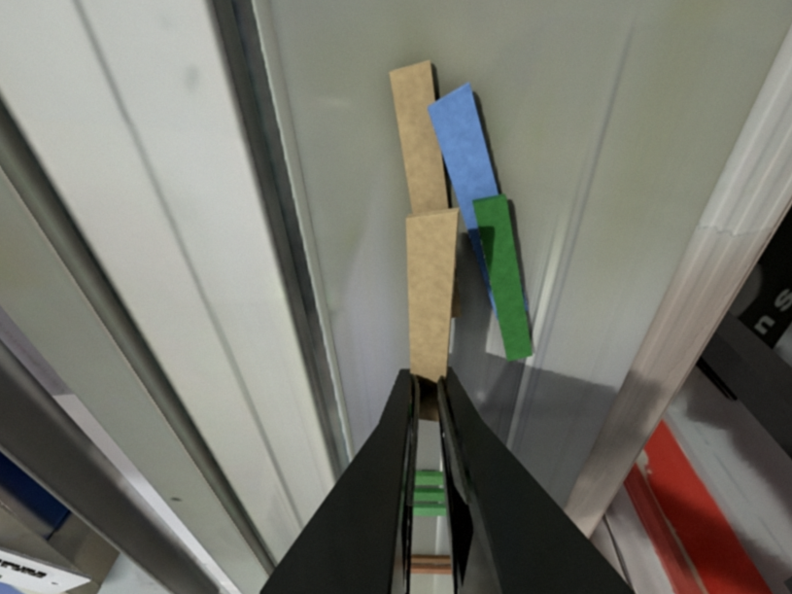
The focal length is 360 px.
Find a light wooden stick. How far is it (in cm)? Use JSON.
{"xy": [428, 333], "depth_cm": 11.2}
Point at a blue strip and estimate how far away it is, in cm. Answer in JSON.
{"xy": [444, 113], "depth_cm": 10.0}
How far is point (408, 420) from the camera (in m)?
0.10
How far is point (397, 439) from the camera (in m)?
0.09
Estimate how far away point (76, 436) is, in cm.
21.3
